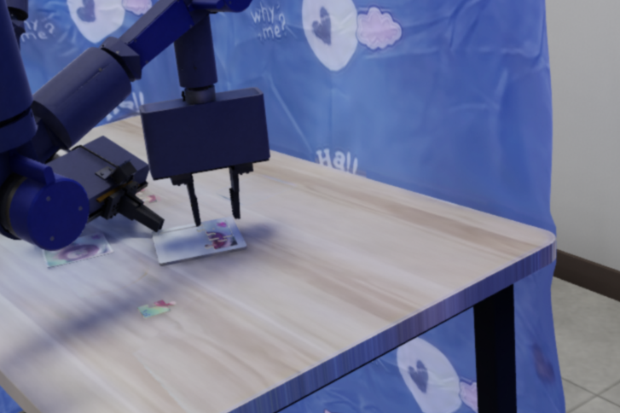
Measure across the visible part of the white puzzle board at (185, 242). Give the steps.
True size: about 11.1 cm
Edges: (155, 249), (240, 232)
Size in the image = sqrt((240 - 155)^2 + (249 - 232)^2) = 87 px
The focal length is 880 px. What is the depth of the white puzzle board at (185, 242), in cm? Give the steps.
Distance = focal length * true size / size in the image = 880 * 11.1 / 87 = 112.3 cm
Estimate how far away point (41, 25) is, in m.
1.611
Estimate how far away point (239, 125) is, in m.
1.074
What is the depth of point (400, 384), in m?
1.388
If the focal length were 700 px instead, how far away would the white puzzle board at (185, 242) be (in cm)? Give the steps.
Distance = focal length * true size / size in the image = 700 * 11.1 / 87 = 89.3 cm
